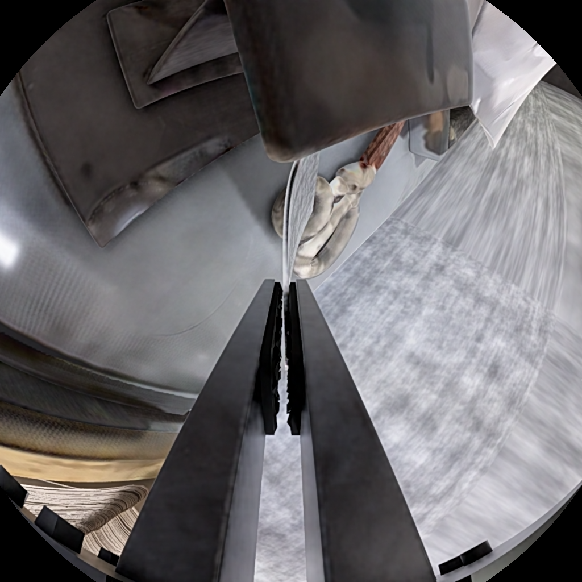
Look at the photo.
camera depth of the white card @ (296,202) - 10.0 centimetres
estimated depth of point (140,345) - 13.3 centimetres
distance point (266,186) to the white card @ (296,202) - 5.2 centimetres
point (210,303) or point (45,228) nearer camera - point (45,228)
